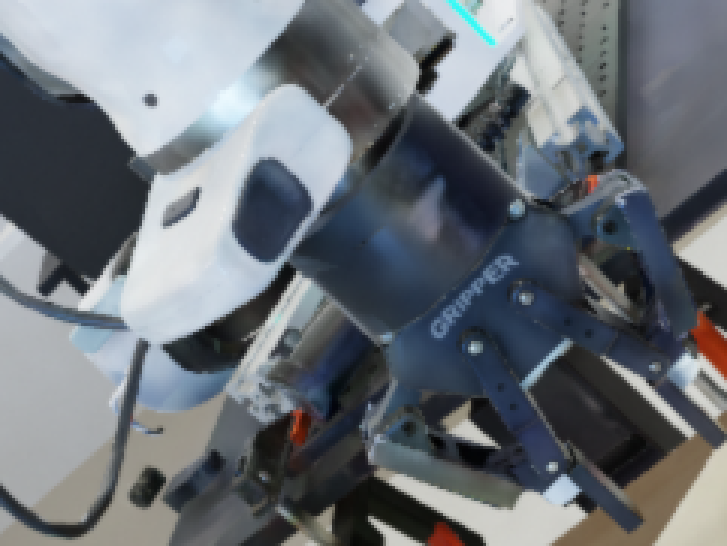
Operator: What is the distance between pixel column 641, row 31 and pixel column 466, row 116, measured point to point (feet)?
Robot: They're about 0.7 ft apart.
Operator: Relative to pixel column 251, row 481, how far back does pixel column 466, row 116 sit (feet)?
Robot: The gap is 1.1 ft.
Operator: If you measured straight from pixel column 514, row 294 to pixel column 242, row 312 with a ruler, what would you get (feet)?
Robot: 2.4 ft
